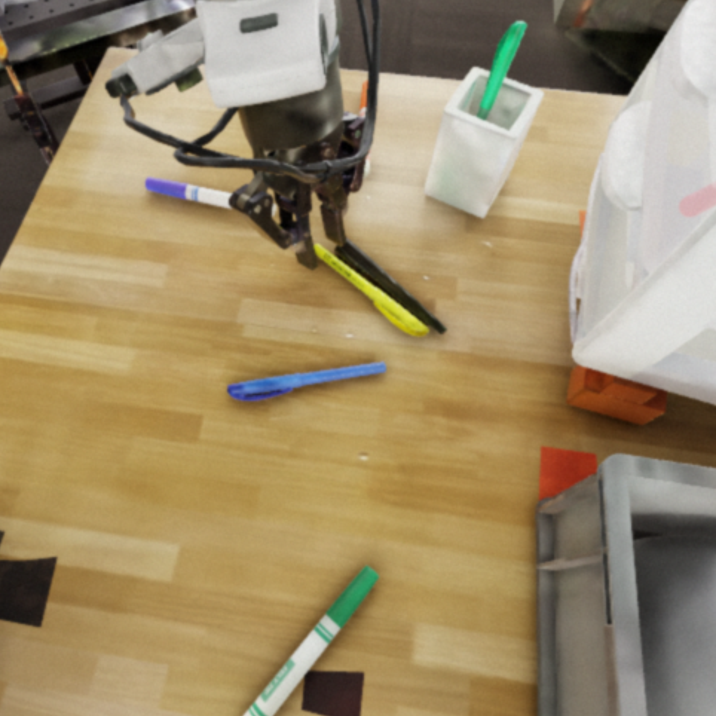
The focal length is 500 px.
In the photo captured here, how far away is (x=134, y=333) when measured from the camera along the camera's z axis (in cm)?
44.5

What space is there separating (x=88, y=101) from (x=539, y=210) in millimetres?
518

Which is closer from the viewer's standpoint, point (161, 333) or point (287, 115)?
point (287, 115)

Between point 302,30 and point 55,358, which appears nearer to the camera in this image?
point 302,30

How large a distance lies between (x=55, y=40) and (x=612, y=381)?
724 mm

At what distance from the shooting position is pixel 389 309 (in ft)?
1.518

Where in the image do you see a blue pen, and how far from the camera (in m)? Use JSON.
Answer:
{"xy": [318, 376], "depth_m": 0.426}

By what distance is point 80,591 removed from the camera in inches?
13.58

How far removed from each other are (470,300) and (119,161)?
400mm

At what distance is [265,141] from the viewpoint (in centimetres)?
35.8

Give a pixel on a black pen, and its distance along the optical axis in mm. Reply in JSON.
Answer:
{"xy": [407, 299], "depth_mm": 467}

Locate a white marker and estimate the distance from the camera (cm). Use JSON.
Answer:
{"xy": [266, 710], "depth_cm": 31.0}

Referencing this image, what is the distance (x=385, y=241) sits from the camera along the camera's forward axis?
1.673ft

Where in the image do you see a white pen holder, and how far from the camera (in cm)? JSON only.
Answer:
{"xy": [471, 176], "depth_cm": 49.4}

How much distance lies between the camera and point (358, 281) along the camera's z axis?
474mm

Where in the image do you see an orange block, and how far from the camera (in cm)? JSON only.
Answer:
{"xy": [584, 391], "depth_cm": 41.6}

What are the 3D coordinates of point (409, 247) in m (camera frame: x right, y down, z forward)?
(0.049, -0.107, 0.508)

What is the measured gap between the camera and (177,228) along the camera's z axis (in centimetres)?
50.3

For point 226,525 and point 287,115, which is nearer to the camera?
point 287,115

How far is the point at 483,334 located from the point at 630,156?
0.549 feet

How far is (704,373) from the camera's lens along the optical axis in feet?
1.221

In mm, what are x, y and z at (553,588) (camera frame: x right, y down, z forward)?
(139, 167, 364)
